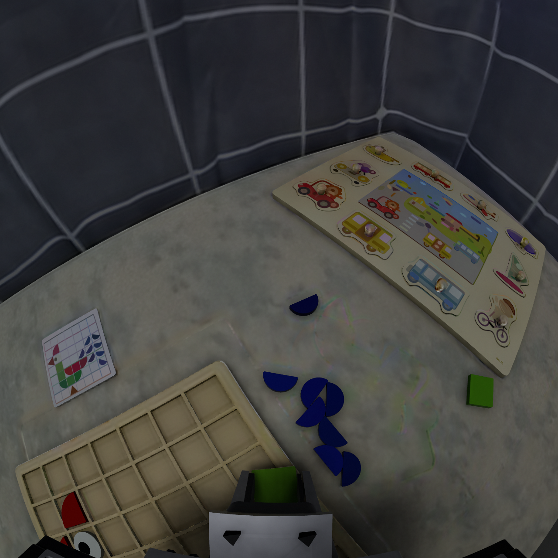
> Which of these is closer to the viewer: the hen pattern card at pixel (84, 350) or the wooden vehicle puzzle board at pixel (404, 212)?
the hen pattern card
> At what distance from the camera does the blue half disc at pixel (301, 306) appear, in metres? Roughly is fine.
Around 0.22 metres.
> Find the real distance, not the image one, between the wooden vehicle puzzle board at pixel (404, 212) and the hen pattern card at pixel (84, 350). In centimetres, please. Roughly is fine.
Looks like 34 centimetres.
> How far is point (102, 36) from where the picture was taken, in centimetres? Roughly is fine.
That's 14 centimetres.
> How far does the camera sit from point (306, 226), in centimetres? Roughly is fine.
Close to 28 centimetres.
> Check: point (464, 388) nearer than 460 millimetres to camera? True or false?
True
